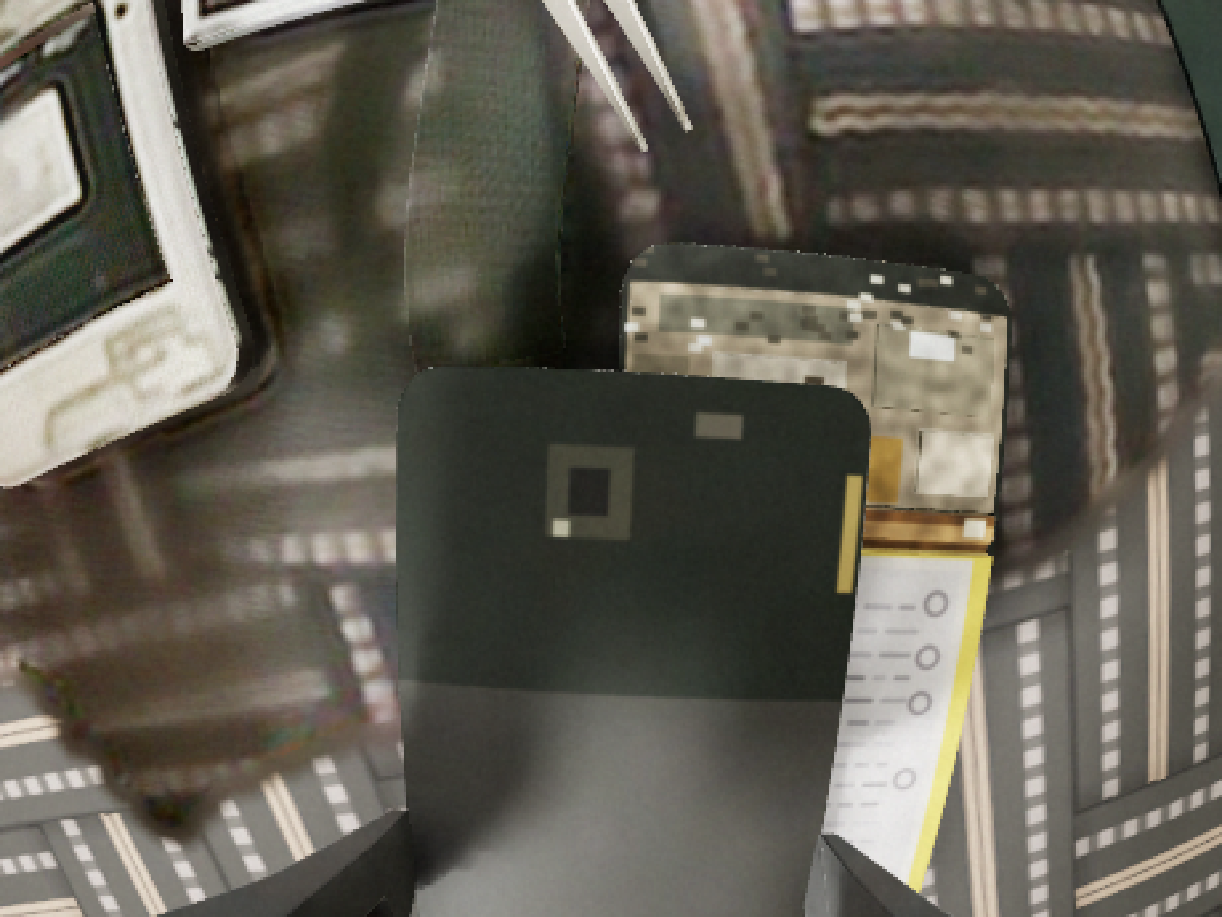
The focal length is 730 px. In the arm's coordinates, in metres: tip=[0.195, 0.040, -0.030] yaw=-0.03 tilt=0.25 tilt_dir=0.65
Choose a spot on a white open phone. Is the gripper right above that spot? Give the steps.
White open phone: at (25, 9)
Where the gripper would land: (581, 751)
Error right in the picture ≈ -0.119 m
Error up in the picture ≈ 0.145 m
Picture right, in the arm's axes = (cos(yaw), sin(yaw)) = (cos(-0.03), sin(-0.03)) = (1.000, -0.030)
Picture up, in the arm's axes = (-sin(yaw), cos(yaw)) = (0.030, 1.000)
Move = error right · picture right + error up · picture up = -0.119 · (1.000, -0.030) + 0.145 · (0.030, 1.000) = (-0.115, 0.149) m
Target = tip + move = (0.195, 0.040) + (-0.115, 0.149) = (0.080, 0.189) m
Length of the move = √((-0.115)² + 0.149²) = 0.188 m
Lined up (within 0.02 m)? 0.188 ≥ 0.02, so no
